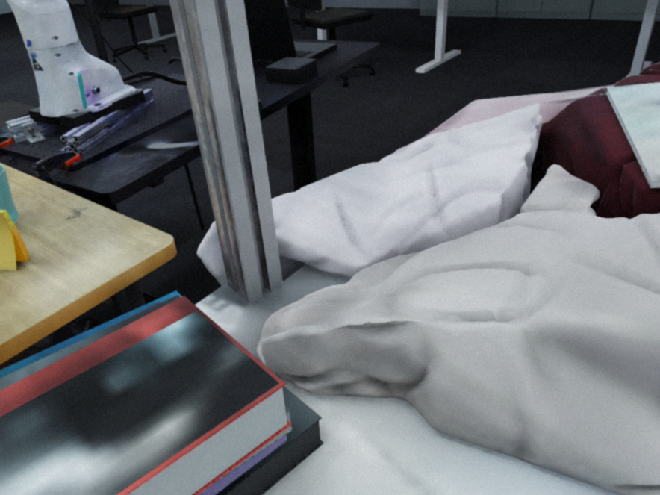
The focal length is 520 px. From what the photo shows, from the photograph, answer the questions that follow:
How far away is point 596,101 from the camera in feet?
2.321

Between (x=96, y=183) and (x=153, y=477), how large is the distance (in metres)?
0.829

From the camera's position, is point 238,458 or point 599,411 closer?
point 238,458

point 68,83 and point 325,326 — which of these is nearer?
point 325,326

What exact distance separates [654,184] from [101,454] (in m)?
0.547

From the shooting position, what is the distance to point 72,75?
106.6 centimetres

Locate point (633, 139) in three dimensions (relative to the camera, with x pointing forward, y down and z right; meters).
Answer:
(0.609, -0.120, 0.332)

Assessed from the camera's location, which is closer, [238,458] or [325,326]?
[238,458]

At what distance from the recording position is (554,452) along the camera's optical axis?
41.8 cm

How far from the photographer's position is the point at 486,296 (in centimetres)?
44.6

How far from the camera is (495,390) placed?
1.401 ft

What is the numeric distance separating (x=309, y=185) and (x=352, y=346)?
1.041 feet

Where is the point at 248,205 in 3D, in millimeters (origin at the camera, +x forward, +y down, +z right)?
(590, -48, -94)

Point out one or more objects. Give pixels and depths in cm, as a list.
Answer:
- pale cloth [530,331]: 41.6 cm
- red-bordered black book [108,443]: 28.3 cm

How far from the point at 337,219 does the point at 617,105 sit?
36.8cm

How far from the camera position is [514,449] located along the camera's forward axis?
0.440 meters

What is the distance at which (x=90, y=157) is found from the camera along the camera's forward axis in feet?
3.443

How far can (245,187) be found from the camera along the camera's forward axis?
0.577 meters
